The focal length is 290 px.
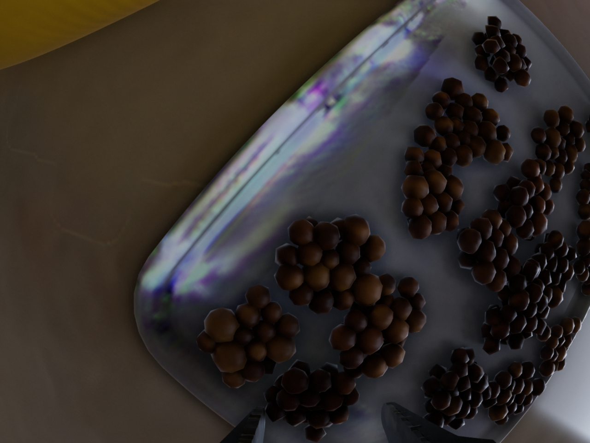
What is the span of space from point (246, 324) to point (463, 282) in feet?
0.213

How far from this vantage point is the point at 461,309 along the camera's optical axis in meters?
0.077

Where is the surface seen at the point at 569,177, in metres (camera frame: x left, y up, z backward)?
(-0.113, 0.018, -0.080)

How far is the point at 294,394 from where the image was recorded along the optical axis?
0.066m

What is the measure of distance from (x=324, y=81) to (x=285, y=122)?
0.018 m

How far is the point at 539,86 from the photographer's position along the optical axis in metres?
0.082

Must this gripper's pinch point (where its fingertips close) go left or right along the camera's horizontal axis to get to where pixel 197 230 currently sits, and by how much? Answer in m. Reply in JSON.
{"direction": "left", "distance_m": 0.035}

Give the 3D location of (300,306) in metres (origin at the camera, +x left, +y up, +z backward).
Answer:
(-0.002, -0.023, -0.077)

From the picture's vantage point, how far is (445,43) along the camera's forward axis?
0.082m

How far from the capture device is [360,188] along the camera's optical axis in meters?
0.079

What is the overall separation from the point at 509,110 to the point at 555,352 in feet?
0.309

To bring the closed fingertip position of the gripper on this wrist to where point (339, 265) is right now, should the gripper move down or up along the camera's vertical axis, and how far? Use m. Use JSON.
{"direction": "up", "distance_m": 0.042}

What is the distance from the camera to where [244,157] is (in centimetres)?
7.6

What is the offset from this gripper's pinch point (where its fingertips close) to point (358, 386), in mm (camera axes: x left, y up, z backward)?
(-11, 4, -8)

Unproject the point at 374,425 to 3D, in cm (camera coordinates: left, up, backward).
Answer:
(-2.5, -6.5, -7.4)

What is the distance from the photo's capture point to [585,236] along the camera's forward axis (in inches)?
2.83

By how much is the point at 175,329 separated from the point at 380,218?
0.068m

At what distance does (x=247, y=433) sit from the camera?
0.049 meters

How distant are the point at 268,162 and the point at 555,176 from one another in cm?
10.6

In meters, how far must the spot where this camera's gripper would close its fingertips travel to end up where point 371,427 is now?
0.022

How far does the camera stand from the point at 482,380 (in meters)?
0.066

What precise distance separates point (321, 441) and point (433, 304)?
0.056 meters
